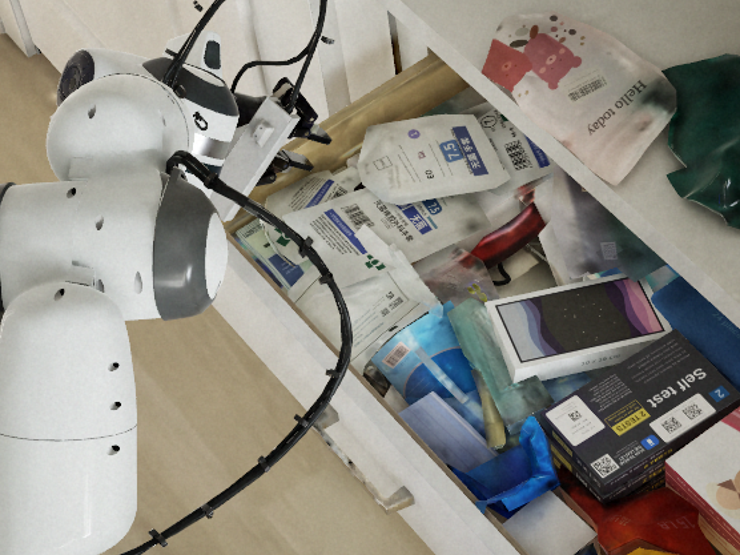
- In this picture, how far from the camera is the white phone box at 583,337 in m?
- I'd say 2.14 meters.
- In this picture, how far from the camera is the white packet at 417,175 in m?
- I'd say 2.32 meters.
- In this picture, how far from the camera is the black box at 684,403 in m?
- I'd say 2.08 meters.
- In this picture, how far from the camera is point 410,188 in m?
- I'd say 2.30 meters.
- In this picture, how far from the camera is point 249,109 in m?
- I'd say 2.14 meters.
